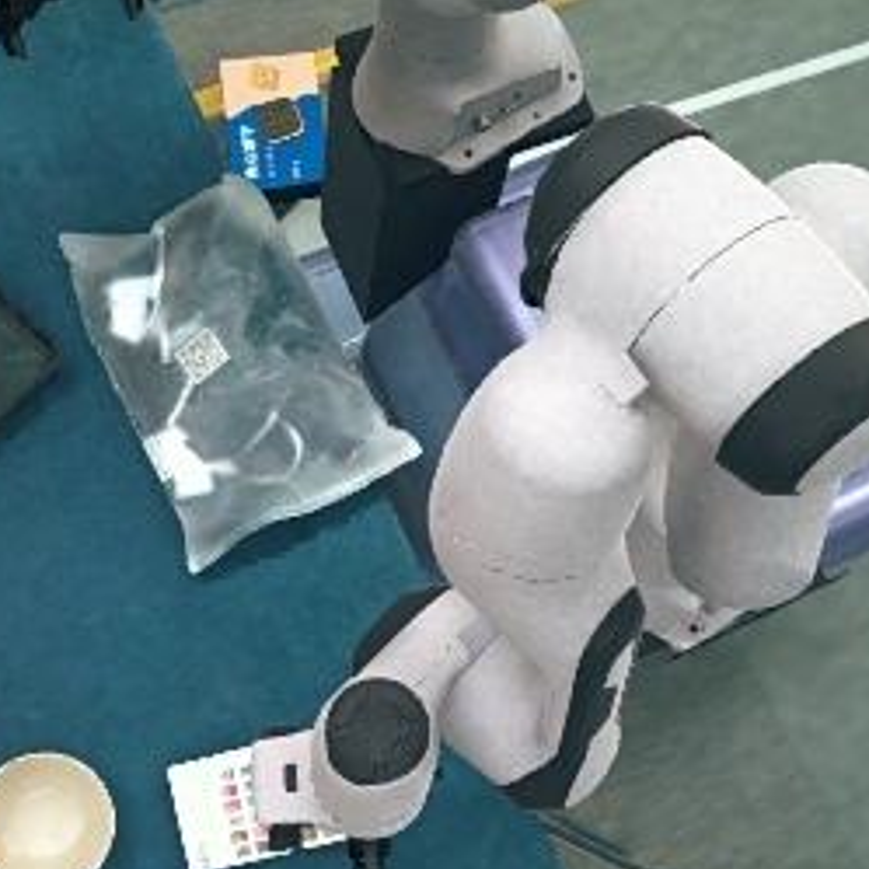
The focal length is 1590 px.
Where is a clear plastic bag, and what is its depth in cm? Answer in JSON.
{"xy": [228, 364], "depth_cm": 140.9}
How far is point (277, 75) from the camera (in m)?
2.314
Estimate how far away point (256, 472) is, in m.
1.418
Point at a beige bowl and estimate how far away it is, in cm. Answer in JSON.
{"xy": [54, 807], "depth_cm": 137.1}
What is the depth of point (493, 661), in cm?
107.5
